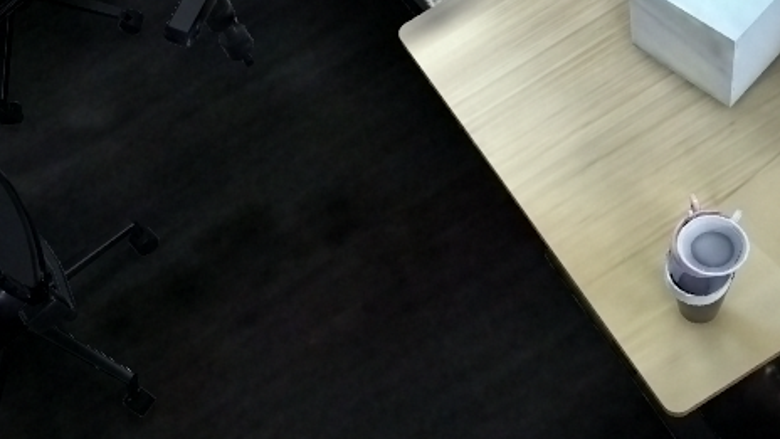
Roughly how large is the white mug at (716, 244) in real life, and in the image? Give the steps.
Real size ~ 7.1 cm
Endpoints: (677, 252), (747, 239)
Apparent size = sqrt((747 - 677)**2 + (252 - 239)**2) = 71 px
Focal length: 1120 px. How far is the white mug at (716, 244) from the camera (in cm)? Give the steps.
Distance from the camera = focal length * real size / apparent size = 1120 * 7.1 / 71 = 112.0 cm
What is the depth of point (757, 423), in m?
2.180
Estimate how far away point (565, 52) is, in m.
1.573
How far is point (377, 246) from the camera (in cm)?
254.2
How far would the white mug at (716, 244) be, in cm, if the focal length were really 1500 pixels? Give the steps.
Distance from the camera = focal length * real size / apparent size = 1500 * 7.1 / 71 = 150.0 cm
